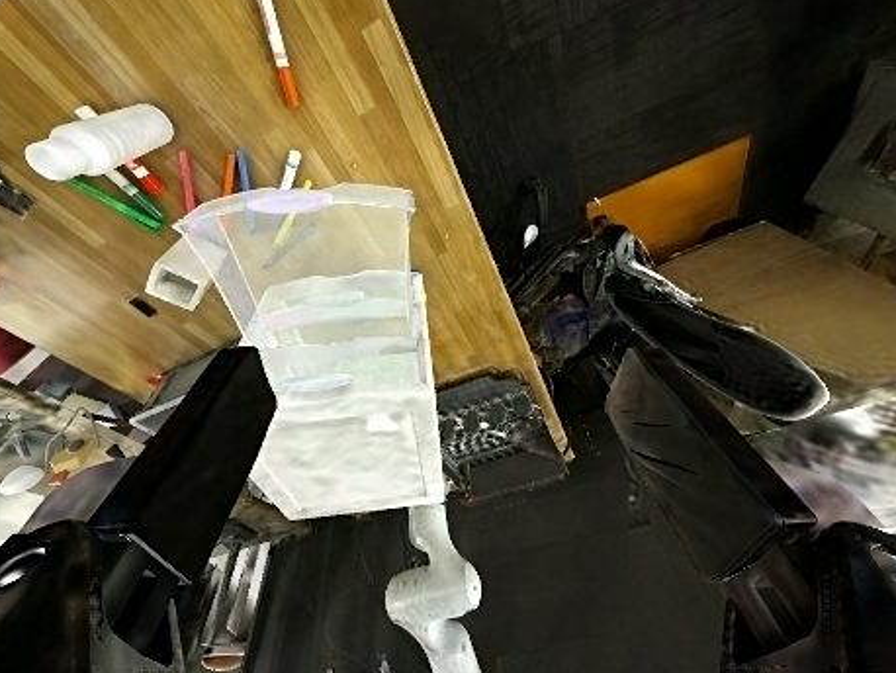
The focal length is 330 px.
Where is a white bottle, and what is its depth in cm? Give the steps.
Position in the image: (137, 135)
Edges: (105, 113), (120, 166)
Apparent span = √((120 − 105)² + (166 − 113)²) = 55 px
Real span ≈ 5.9 cm
Distance = focal length × real span ÷ apparent span = 330 × 5.9 ÷ 55 = 35.4 cm
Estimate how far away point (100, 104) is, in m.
0.431
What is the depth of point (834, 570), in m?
0.038
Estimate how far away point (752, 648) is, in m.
0.048
